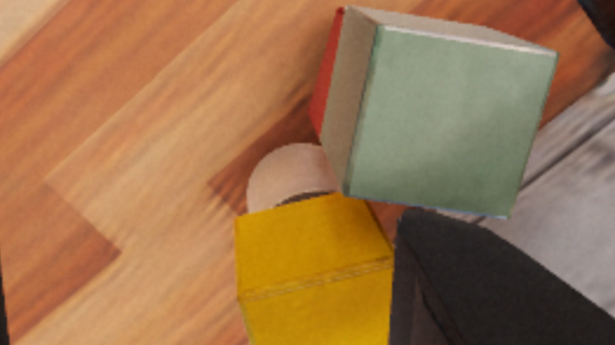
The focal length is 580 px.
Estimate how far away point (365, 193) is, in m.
0.10
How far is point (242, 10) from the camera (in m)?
0.14
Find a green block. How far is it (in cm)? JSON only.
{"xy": [383, 144], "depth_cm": 9.3}
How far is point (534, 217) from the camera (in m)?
0.13
